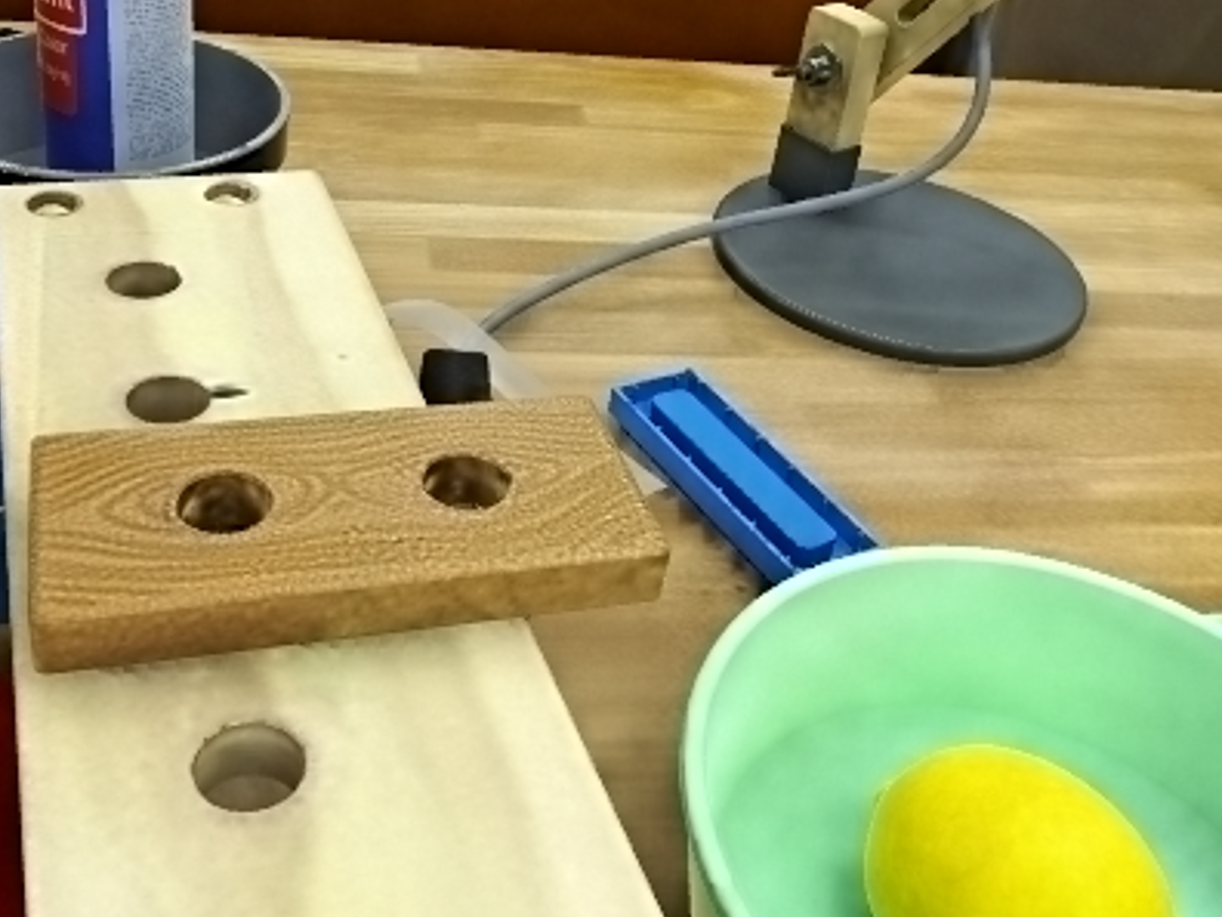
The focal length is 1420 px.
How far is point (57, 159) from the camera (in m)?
0.48
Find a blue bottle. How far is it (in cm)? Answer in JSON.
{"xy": [103, 81], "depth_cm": 46.4}
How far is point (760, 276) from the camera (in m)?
0.54
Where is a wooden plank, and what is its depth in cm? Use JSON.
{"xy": [325, 566], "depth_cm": 19.6}
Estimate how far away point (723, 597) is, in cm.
39.5
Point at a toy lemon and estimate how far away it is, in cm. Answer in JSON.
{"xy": [970, 912], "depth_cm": 26.7}
